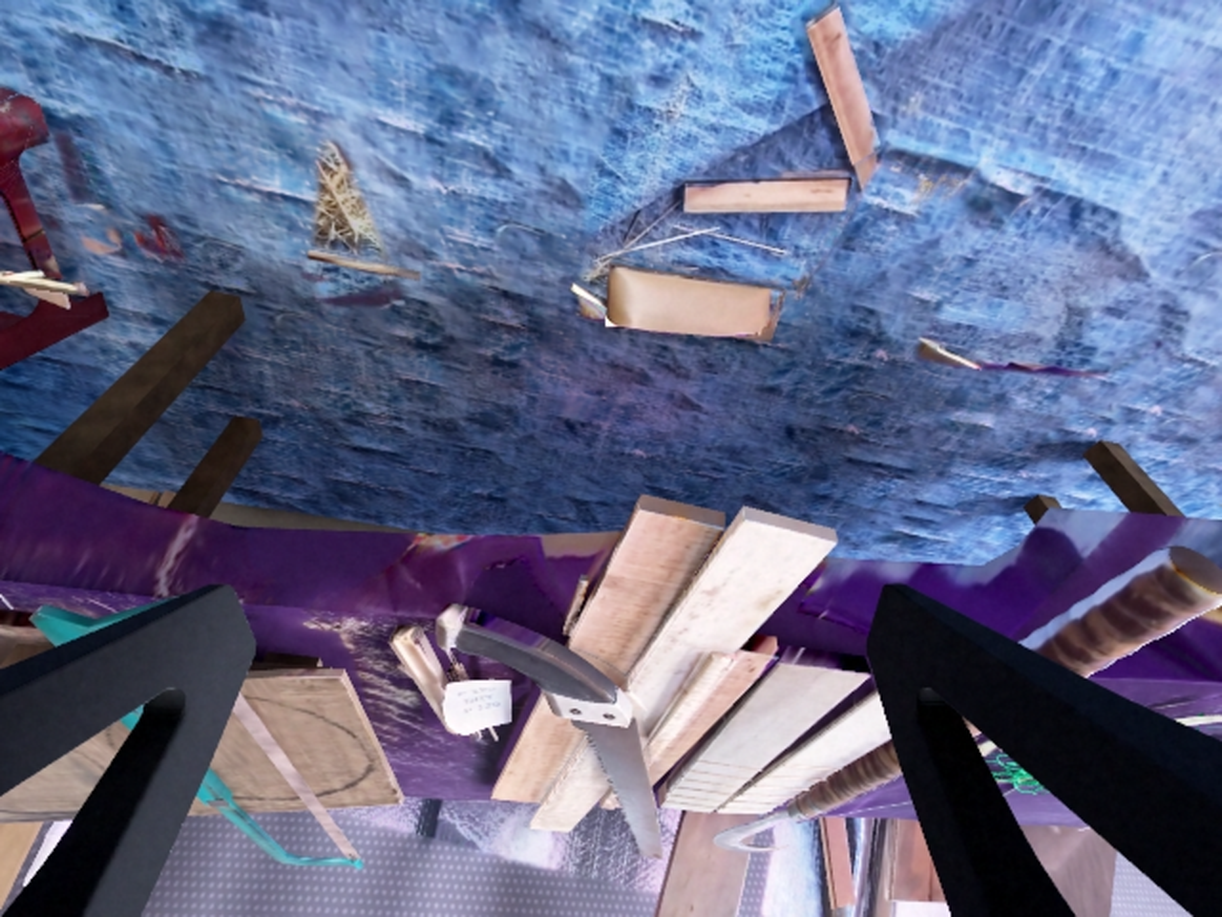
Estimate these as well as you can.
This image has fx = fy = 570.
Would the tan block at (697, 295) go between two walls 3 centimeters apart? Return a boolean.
false
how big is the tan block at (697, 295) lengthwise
Tip to tip, the tan block at (697, 295) measures about 24.8 centimeters.
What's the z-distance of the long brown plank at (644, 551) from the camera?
In this image, the depth of the long brown plank at (644, 551) is roughly 32.9 centimeters.
